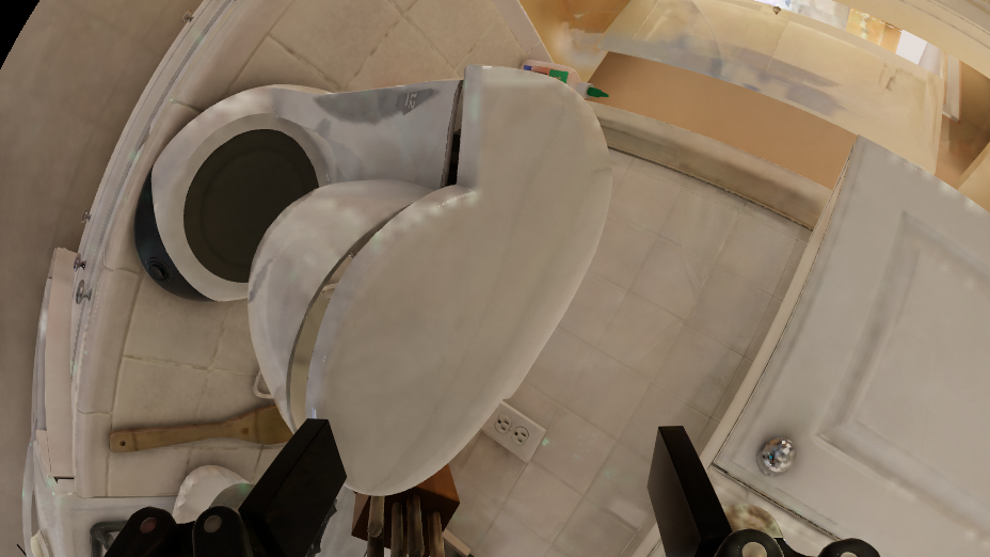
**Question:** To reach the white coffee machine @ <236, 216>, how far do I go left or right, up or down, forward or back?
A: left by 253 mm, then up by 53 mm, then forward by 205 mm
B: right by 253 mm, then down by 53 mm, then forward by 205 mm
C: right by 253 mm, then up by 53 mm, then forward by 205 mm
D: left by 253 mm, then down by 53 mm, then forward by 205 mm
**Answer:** A

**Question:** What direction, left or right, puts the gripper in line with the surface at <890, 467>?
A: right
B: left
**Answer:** A

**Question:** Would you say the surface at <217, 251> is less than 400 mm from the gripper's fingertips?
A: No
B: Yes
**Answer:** B

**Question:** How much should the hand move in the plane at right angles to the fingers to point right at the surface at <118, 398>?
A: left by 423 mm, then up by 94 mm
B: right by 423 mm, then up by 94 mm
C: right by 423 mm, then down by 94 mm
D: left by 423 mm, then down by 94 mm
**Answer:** D

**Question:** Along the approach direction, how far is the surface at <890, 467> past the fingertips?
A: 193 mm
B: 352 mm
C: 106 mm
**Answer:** C

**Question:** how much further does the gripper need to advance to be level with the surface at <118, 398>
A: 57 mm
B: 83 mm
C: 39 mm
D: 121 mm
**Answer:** D

